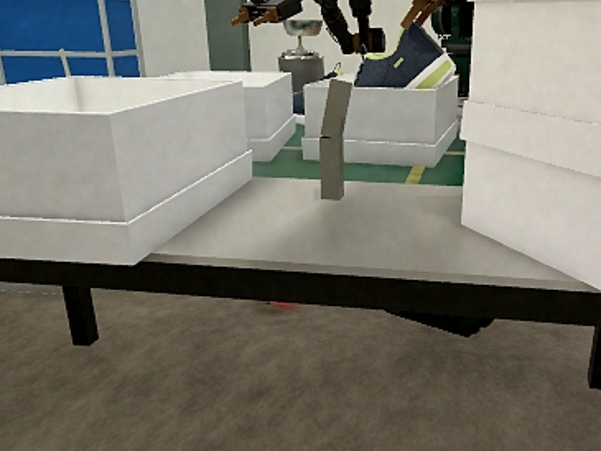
the surface at (583, 4) depth estimate: 426 millimeters
depth at the surface at (567, 321): 712 millimeters
larger camera distance the surface at (302, 71) or the surface at (501, 139): The surface at (302, 71)
the surface at (79, 195) depth from viewpoint: 524 millimeters
